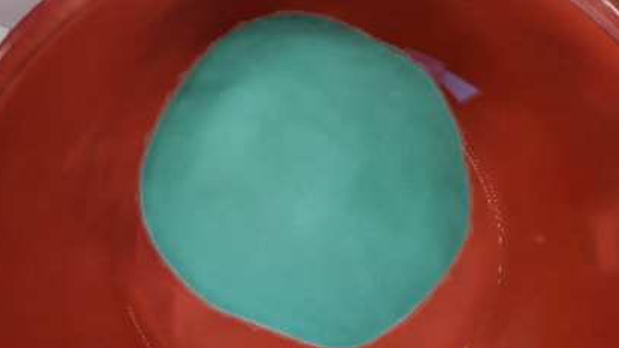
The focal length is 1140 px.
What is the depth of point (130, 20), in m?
0.217
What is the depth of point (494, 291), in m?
0.266
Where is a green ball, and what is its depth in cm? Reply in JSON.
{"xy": [276, 121], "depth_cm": 19.8}
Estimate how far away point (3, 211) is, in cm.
23.1
